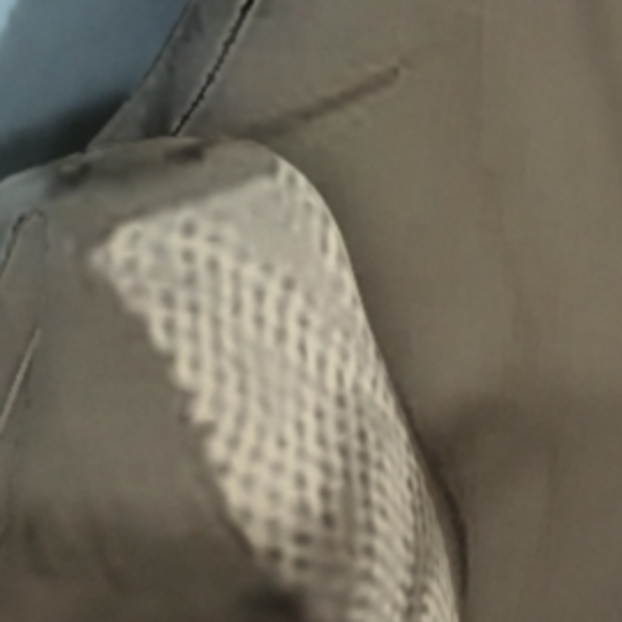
**Question:** Between point (516, 276) and point (366, 463), which is nearer the lens? Reply in plain English.
**Answer:** That would be point (366, 463).

**Question:** Which one is closer to the lens, point (331, 514) or point (532, 102), in this image? Reply in plain English.
**Answer:** Point (331, 514) is closer.

**Question:** how far away is the hat at (375, 112) from the camera in this shot
Reply in plain English.
**Answer:** I'd estimate 9.4 centimetres.

**Question:** Let me check the distance from point (366, 463) to point (532, 102). Reply in plain English.
**Answer:** Close to 6.1 centimetres.

**Question:** farther from camera: point (188, 576) or point (1, 82)? Reply in plain English.
**Answer:** The farther one is point (1, 82).

**Question:** Can you tell how far point (461, 274) is from the camera? Reply in plain English.
**Answer:** Close to 10.6 centimetres.

**Question:** What distance is there between point (1, 82) and the hat at (375, 112)? Reply in plain English.
**Answer:** It comes to 7.8 centimetres.

